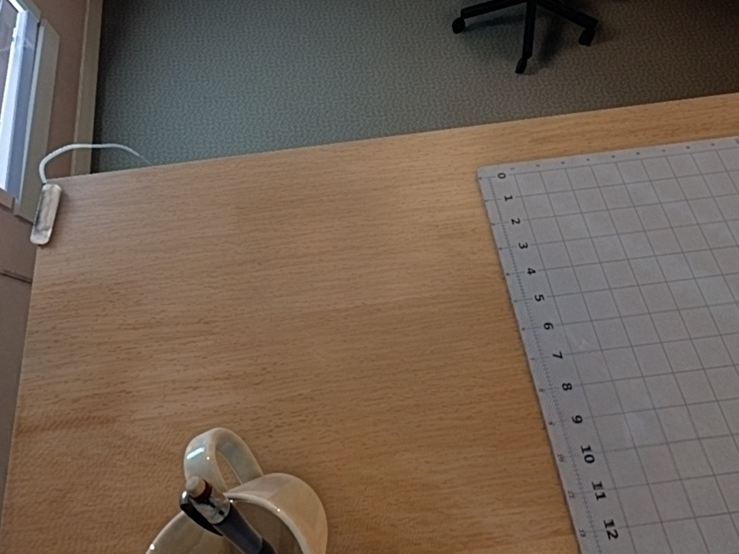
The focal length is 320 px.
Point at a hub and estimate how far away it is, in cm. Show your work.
Location: (49, 214)
Edge pixels: (38, 244), (53, 184)
Size in the image = √((53 - 38)² + (244 - 184)²) = 62 px
Real size ≈ 6.3 cm
Distance = focal length · real size / size in the image = 320 · 6.3 / 62 = 32.5 cm
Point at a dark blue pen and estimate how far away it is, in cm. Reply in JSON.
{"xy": [254, 547], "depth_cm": 15.8}
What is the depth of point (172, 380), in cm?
27.2
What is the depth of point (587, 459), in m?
0.246
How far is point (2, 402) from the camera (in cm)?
87.7
